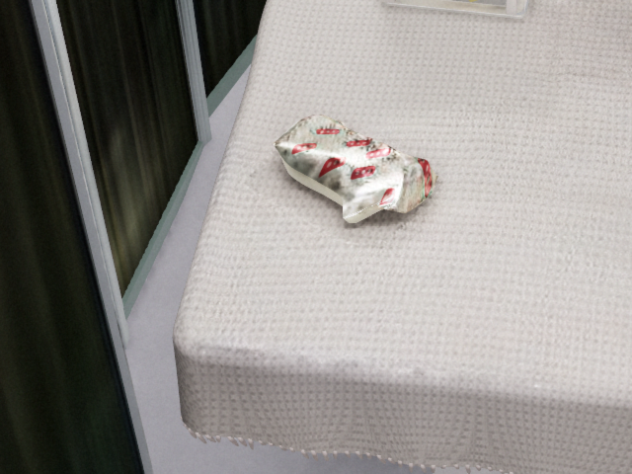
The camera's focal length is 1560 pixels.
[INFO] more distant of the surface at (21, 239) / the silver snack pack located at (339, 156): the silver snack pack located at (339, 156)
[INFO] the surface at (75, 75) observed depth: 2.02 m
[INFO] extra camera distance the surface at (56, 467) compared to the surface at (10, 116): 0.21 m
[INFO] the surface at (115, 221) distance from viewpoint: 2.25 m
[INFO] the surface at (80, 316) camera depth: 1.40 m
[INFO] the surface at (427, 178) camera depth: 1.48 m
